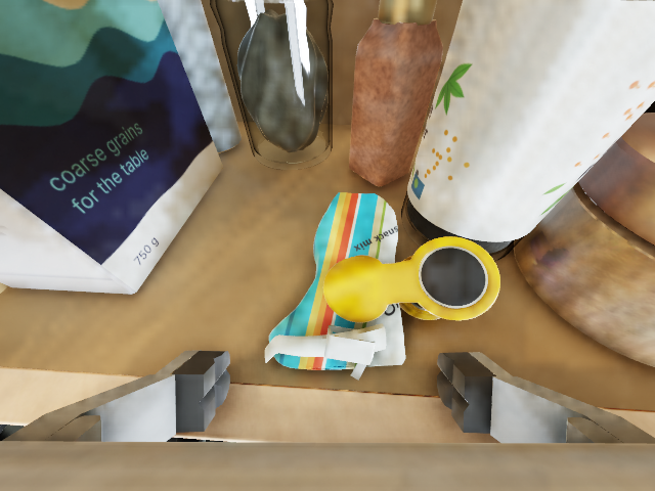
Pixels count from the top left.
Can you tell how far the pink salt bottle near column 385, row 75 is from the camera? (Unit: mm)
138mm.
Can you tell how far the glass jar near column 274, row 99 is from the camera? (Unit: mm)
164mm.
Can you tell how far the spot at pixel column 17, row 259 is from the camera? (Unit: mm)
110mm.
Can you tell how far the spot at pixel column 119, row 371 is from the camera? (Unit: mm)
106mm.
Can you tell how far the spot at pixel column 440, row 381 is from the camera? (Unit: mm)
82mm.
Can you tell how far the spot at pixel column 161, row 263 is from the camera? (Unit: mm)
145mm.
